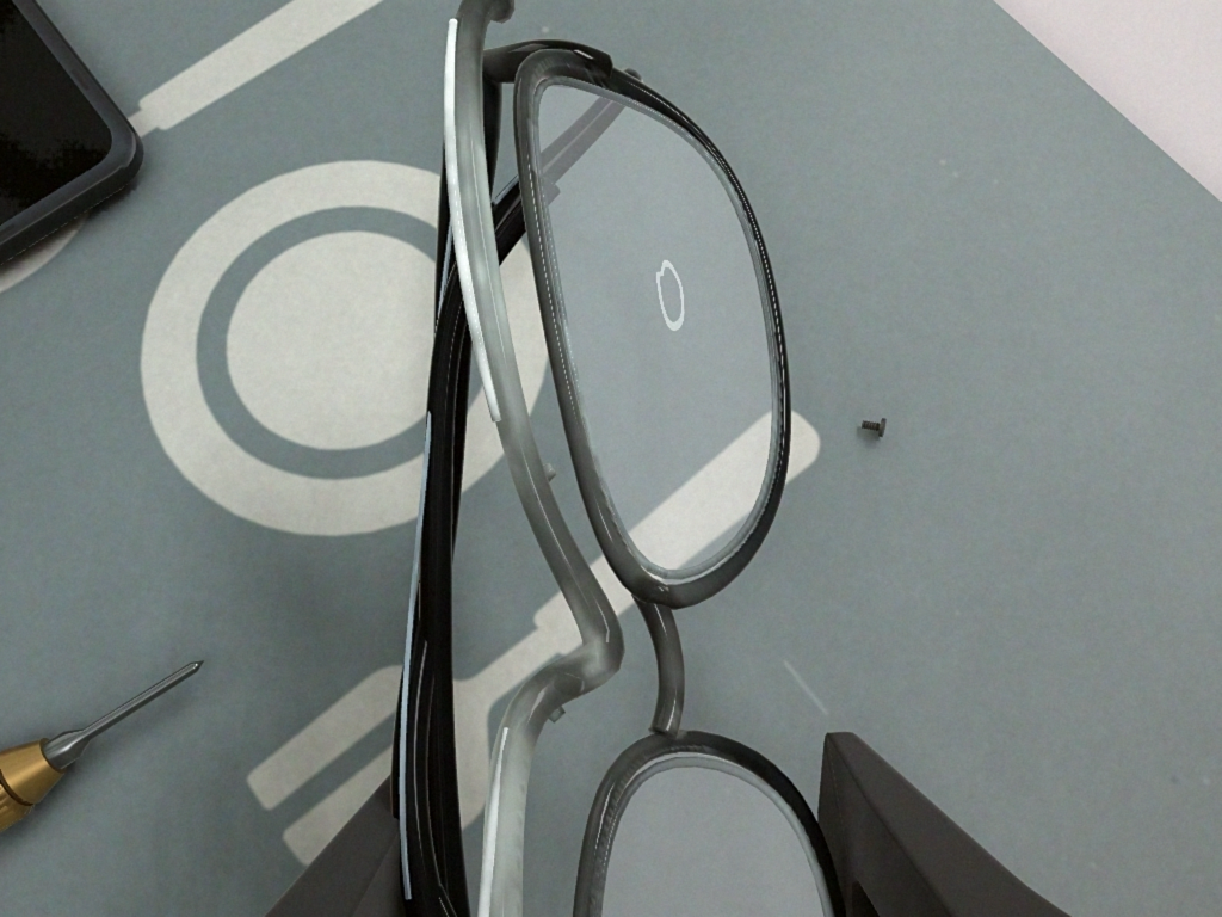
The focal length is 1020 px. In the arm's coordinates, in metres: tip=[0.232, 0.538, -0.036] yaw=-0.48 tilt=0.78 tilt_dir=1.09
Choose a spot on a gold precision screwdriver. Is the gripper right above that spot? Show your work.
Gold precision screwdriver: pixel (24, 762)
Where the gripper would land: (623, 789)
Offset right in the image ≈ -0.089 m
Offset up in the image ≈ 0.007 m
Image right, in the arm's axes = (cos(yaw), sin(yaw)) = (cos(-0.48), sin(-0.48)) = (0.887, -0.462)
Image up, in the arm's axes = (-sin(yaw), cos(yaw)) = (0.462, 0.887)
Move = offset right × image right + offset up × image up = -0.089 × (0.887, -0.462) + 0.007 × (0.462, 0.887) = (-0.076, 0.047) m
Target = tip + move = (0.232, 0.538) + (-0.076, 0.047) = (0.156, 0.585) m
Distance to move = √((-0.076)² + 0.047²) = 0.089 m
Lined up (within 0.02 m)? 0.089 ≥ 0.02, so no
